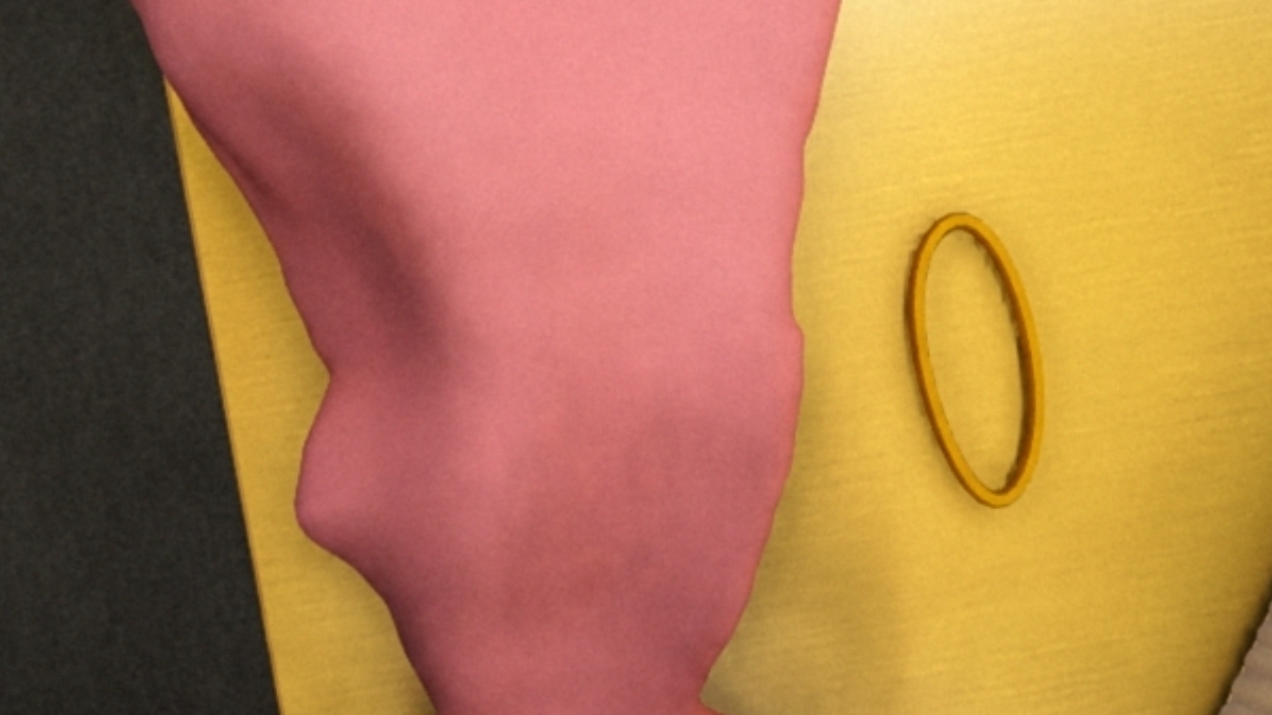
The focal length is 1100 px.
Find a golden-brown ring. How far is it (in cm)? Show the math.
Pixel: (913, 288)
Endpoints: (948, 213), (1006, 506)
Size in pixels = sqrt((1006 - 948)^2 + (506 - 213)^2) = 299 px
Real size ≈ 6.5 cm
Depth = focal length * real size / size in pixels = 1100 * 6.5 / 299 = 23.9 cm
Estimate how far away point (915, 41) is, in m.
0.242
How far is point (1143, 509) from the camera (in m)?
0.242
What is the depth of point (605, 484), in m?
0.202
